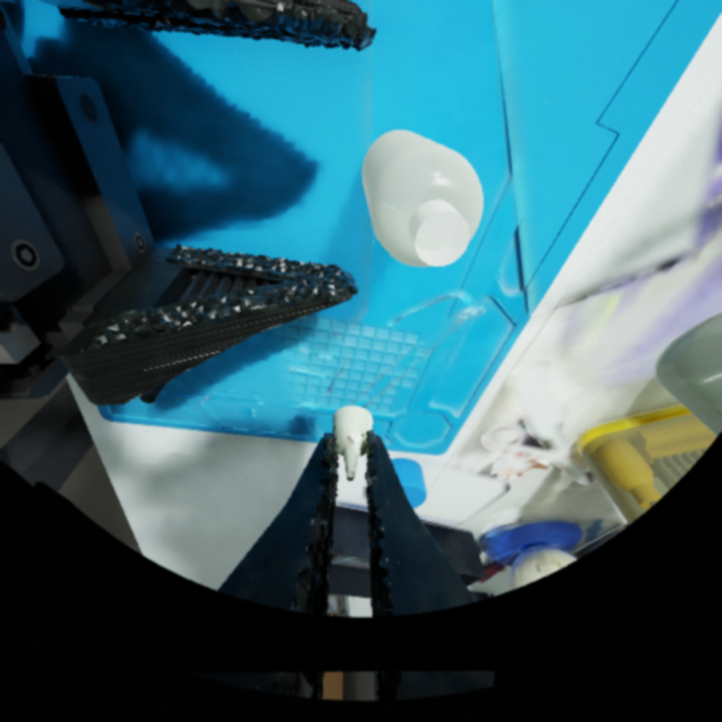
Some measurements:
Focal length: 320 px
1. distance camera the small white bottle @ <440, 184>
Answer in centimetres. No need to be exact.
7cm
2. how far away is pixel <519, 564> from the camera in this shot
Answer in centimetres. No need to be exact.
31cm
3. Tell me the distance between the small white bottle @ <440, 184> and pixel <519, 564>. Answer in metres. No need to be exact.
0.36m
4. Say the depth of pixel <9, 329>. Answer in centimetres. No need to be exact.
8cm
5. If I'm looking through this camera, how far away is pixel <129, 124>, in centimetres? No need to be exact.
11cm
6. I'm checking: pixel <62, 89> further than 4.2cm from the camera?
yes
